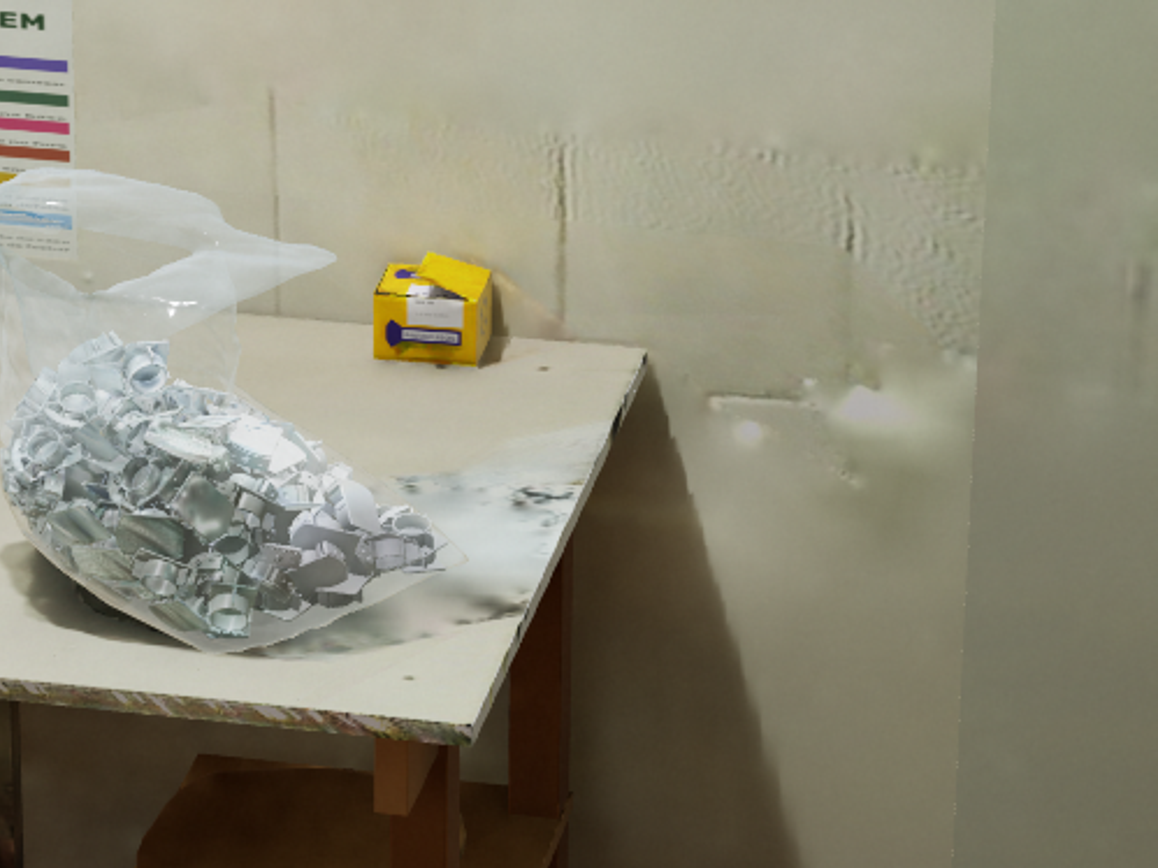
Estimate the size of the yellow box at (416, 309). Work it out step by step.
Real size ≈ 8.8 cm
Edge pixels: (373, 309), (491, 309)
Apparent size = 491 − 373 = 118 px
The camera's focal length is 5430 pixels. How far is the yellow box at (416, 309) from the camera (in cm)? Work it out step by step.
Depth = focal length × real size ÷ apparent size = 5430 × 8.8 ÷ 118 = 404.9 cm
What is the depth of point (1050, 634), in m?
3.893
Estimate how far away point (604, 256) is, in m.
3.850
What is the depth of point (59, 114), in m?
3.897
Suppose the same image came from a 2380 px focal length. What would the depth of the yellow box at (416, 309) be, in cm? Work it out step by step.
Depth = focal length × real size ÷ apparent size = 2380 × 8.8 ÷ 118 = 177.5 cm
